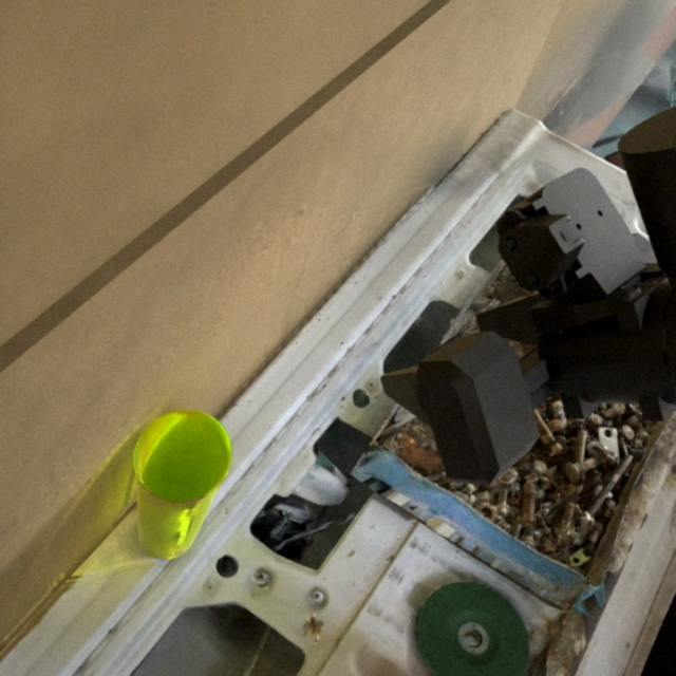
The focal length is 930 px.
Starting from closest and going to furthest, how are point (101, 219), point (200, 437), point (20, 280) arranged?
1. point (20, 280)
2. point (101, 219)
3. point (200, 437)

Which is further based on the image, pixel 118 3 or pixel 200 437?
pixel 200 437

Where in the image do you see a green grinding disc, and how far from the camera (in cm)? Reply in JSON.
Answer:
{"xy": [476, 604], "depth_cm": 80.4}

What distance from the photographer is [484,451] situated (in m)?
0.406

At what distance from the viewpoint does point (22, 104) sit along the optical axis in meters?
0.390

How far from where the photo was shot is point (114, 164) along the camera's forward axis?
0.483m

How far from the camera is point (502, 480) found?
87.2 cm

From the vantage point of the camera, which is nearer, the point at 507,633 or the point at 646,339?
the point at 646,339

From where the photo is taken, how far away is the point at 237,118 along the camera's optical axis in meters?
0.581

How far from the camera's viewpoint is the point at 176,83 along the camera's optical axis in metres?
0.492

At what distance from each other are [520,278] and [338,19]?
0.297 m

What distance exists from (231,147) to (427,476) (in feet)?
1.340

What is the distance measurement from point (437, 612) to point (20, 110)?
1.852ft

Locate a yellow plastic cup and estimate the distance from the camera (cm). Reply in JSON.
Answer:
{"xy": [193, 462], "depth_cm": 76.7}

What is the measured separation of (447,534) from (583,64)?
1.159m

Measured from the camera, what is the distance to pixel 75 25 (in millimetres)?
391

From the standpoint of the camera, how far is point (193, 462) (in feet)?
2.515

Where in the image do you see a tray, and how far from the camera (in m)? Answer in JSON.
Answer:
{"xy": [502, 545], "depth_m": 0.822}

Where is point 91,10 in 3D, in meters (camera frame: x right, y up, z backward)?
(-0.105, 0.139, -0.394)

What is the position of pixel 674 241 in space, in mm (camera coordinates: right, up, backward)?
(132, 38, -364)
